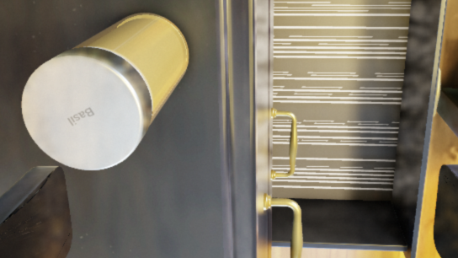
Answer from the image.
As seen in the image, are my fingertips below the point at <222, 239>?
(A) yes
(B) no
B
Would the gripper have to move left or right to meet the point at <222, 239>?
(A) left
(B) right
A
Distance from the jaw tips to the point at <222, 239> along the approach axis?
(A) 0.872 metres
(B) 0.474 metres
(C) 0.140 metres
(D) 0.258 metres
C
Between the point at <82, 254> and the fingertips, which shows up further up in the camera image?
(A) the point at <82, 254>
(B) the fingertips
B
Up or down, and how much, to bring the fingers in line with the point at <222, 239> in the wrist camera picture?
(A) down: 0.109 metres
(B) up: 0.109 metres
A
